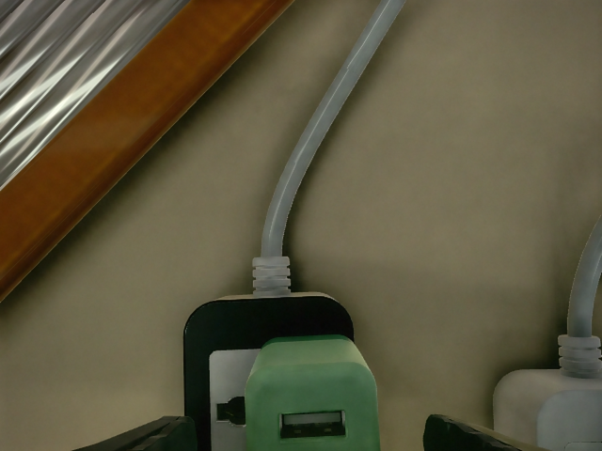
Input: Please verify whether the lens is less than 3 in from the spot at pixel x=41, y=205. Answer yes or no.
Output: No.
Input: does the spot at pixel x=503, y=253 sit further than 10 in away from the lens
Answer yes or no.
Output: No.
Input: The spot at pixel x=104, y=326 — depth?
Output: Approximately 6.8 in.
